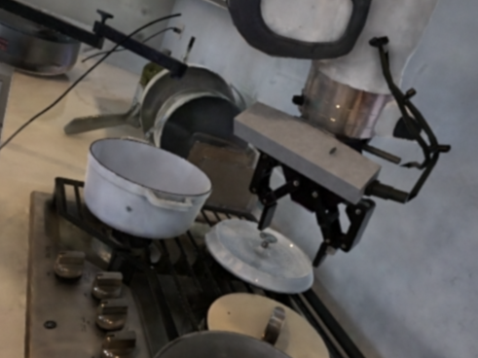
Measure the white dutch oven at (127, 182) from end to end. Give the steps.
Real size ≈ 21.1 cm
Endpoints: (87, 164), (196, 214)
Apparent size = sqrt((196 - 87)^2 + (214 - 164)^2) = 120 px
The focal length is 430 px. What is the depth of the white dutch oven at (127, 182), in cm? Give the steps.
Distance = focal length * real size / apparent size = 430 * 21.1 / 120 = 75.6 cm
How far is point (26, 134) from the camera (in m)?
1.08
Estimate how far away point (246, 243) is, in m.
0.88
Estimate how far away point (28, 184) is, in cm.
87.7
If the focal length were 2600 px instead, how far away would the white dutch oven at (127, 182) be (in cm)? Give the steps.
Distance = focal length * real size / apparent size = 2600 * 21.1 / 120 = 457.2 cm
